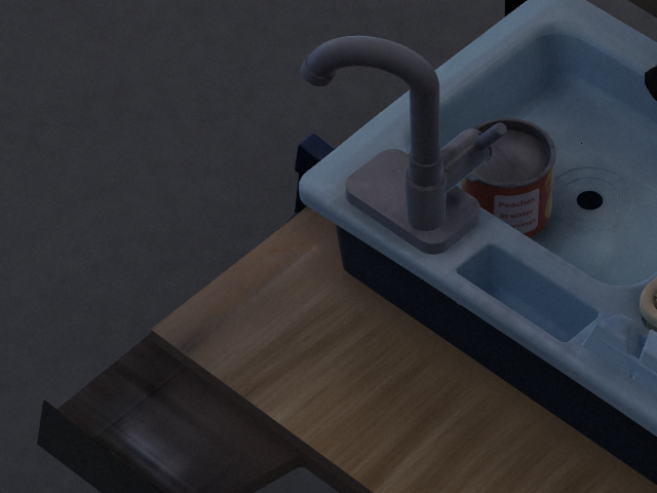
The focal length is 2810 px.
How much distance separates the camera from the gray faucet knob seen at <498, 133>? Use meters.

1.81 m

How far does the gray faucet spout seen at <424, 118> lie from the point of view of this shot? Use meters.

1.77 m

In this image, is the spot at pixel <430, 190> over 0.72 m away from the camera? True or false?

True

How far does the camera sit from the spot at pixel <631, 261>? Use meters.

1.90 m

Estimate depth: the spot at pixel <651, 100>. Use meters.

1.96 m

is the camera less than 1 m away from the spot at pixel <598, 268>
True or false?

False

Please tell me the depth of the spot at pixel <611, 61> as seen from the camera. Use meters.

1.97 m

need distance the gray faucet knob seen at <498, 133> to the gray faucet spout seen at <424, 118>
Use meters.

0.06 m

